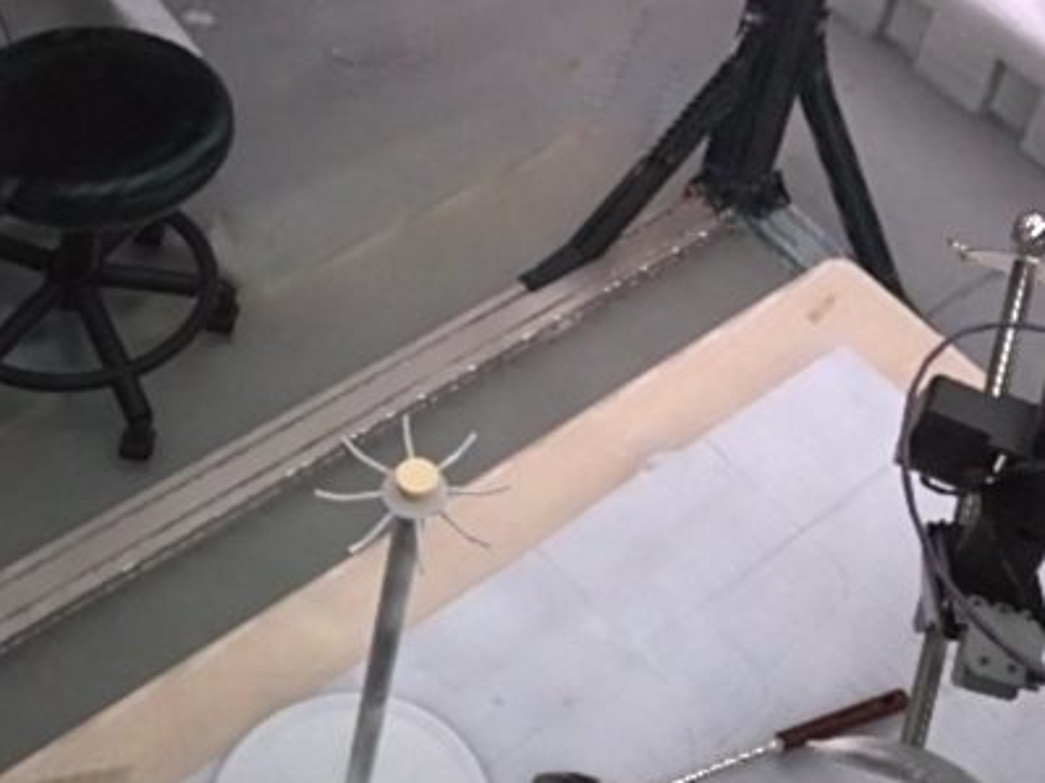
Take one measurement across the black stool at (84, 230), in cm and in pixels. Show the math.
Actual size ~ 44.2 cm
Edges: (73, 392), (100, 26)
Size in pixels = sqrt((100 - 73)**2 + (392 - 26)**2) = 367 px
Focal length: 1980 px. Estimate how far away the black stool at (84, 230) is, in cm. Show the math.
Distance = focal length * actual size / size in pixels = 1980 * 44.2 / 367 = 238.5 cm
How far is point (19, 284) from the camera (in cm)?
257.9
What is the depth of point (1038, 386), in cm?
281.2
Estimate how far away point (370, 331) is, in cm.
264.0
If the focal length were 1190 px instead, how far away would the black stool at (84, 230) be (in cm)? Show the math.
Distance = focal length * actual size / size in pixels = 1190 * 44.2 / 367 = 143.3 cm
